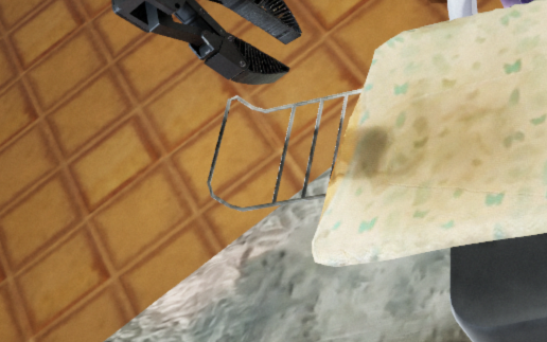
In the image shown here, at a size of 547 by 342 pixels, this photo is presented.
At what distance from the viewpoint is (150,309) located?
230.9 cm

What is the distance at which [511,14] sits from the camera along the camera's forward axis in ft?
3.87

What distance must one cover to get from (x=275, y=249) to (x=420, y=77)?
107.8 centimetres

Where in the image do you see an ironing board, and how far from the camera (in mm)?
(444, 122), 1138 mm

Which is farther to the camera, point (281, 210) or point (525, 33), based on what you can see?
point (281, 210)

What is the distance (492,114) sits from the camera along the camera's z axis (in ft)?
3.66

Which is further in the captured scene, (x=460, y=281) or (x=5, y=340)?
(x=5, y=340)

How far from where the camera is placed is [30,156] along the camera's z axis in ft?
9.25

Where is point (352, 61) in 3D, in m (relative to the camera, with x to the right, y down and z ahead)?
(0.154, -0.213, 2.470)

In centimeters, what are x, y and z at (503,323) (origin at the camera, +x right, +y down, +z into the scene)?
(28.7, 19.1, 157.7)

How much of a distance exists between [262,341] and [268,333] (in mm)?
18

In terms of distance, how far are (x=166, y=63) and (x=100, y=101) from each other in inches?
6.97

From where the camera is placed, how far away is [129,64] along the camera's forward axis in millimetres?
2841

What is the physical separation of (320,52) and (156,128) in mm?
390

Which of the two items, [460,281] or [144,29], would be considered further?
[460,281]

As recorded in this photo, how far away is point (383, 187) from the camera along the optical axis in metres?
1.13

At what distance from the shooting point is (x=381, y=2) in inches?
99.78

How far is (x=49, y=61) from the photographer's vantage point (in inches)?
118.59
